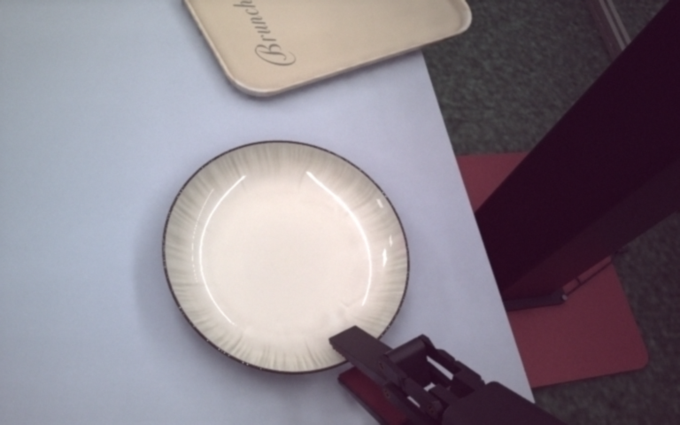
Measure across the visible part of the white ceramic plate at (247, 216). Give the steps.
True size ≈ 18.3 cm
Edge pixels: (189, 324), (380, 188)
Apparent size = √((380 - 189)² + (324 - 188)²) = 234 px
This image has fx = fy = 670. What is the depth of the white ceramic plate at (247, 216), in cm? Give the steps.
Distance from the camera = focal length × true size / apparent size = 670 × 18.3 / 234 = 52.4 cm
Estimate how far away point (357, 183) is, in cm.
53.6
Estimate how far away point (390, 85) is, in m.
0.621
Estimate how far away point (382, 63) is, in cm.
63.1
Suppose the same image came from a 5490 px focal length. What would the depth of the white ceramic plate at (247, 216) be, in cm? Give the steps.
Distance from the camera = focal length × true size / apparent size = 5490 × 18.3 / 234 = 429.3 cm
